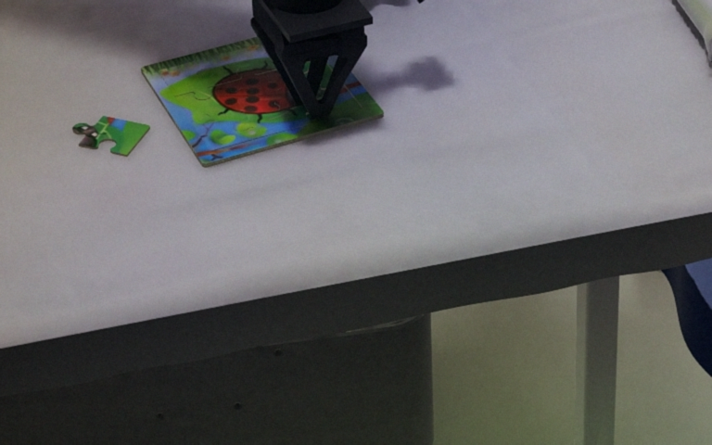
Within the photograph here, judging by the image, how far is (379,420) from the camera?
8.146 ft

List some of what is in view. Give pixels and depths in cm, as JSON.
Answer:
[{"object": "ladybug puzzle board", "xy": [349, 111], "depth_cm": 183.1}]

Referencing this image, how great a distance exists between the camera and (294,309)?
1.664 meters

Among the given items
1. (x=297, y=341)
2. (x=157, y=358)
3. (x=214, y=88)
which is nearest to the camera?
(x=157, y=358)

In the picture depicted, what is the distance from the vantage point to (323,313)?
167.4 centimetres

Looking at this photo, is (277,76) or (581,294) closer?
(277,76)

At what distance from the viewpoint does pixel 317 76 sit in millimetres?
1832

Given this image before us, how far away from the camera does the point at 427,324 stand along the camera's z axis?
8.037 feet

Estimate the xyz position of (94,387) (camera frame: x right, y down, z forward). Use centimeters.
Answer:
(-26.4, 16.7, 240.2)

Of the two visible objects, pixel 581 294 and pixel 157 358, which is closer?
pixel 157 358

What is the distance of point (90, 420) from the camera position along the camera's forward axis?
2.426m

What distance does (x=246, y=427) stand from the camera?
2.462 metres

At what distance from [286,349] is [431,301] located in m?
0.729

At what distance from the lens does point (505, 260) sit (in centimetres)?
168.8

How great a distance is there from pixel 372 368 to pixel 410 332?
0.056 m

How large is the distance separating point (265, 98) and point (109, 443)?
706 mm

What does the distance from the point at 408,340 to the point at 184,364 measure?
23.0 cm

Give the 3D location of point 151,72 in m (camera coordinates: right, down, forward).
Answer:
(-0.162, -0.118, 1.884)
